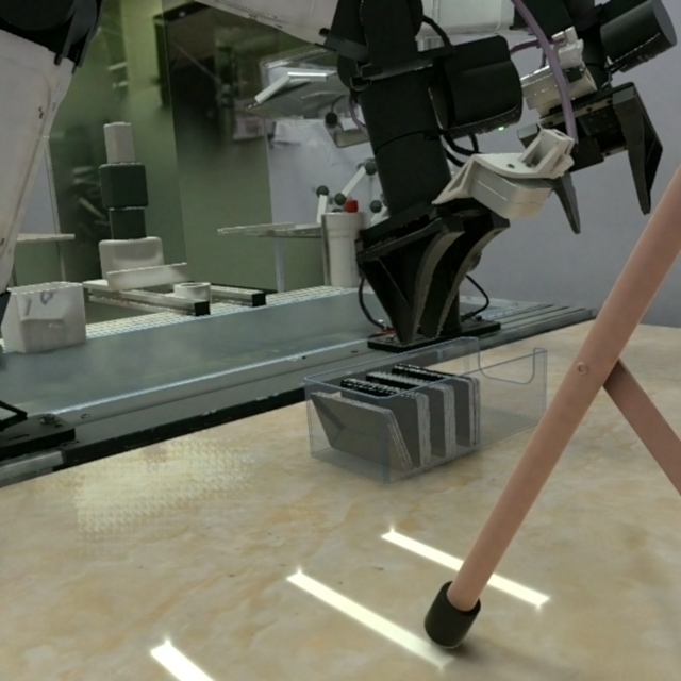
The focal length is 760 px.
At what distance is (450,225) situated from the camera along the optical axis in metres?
0.550

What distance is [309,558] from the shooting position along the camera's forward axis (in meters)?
0.440

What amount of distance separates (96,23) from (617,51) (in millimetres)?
515

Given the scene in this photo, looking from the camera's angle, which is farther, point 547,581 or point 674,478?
point 547,581

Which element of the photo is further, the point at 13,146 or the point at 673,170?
the point at 673,170

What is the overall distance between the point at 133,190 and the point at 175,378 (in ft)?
2.633

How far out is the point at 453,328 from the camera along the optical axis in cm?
98.4

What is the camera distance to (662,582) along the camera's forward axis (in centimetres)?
39.3

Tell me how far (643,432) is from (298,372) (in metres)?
0.622

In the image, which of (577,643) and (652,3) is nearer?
(577,643)

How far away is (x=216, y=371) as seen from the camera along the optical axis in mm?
899

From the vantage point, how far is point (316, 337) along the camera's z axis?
1.069 m

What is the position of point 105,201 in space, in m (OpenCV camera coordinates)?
(-0.485, -0.287, 1.565)

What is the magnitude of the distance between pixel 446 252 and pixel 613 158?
0.624 m

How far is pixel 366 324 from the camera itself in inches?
45.41

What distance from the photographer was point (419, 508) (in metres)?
0.500

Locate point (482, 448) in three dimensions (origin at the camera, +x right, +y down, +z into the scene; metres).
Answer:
(0.113, 0.086, 0.604)
